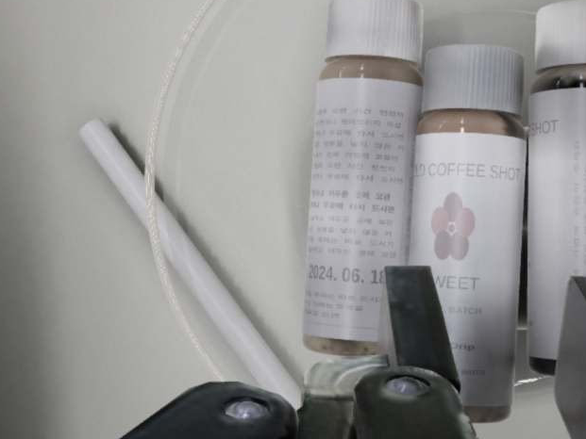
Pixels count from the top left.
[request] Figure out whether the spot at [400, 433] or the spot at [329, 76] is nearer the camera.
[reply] The spot at [400, 433] is closer to the camera.
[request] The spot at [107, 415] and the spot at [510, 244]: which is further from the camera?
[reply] That's the spot at [107, 415].
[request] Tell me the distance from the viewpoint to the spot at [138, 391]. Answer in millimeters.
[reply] Its depth is about 287 mm.
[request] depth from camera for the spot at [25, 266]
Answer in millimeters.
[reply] Estimated at 296 mm.
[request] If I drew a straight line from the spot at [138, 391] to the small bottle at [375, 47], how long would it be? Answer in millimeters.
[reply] Looks like 116 mm.
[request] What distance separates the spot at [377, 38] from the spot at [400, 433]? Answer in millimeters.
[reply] Looks like 129 mm.
